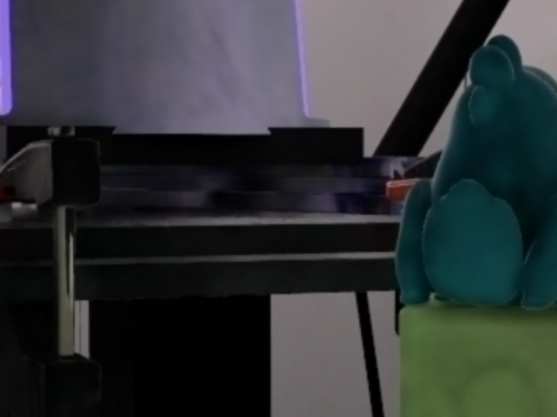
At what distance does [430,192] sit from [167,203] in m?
0.52

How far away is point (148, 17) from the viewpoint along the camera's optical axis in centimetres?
88.8

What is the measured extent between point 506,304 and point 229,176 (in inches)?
20.00

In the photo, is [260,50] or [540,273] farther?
[260,50]

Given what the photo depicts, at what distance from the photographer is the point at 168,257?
30.84 inches

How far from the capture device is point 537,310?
0.52 metres

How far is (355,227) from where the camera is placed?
81.9cm

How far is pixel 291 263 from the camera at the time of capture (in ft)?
2.50

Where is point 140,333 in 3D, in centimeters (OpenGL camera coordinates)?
(-5.7, -5.2, -82.3)

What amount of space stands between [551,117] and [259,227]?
0.935 ft

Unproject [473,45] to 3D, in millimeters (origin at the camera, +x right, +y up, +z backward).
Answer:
(132, 110, -1335)

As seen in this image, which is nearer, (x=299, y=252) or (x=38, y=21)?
(x=299, y=252)

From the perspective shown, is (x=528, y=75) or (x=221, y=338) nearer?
(x=528, y=75)

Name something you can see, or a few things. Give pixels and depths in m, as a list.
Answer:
- teal toy (540,226): 0.521 m

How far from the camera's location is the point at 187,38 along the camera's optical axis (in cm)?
89.0

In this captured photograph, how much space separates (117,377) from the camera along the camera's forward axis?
0.85m

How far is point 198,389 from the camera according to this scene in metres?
0.83

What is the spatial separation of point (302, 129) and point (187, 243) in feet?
0.46
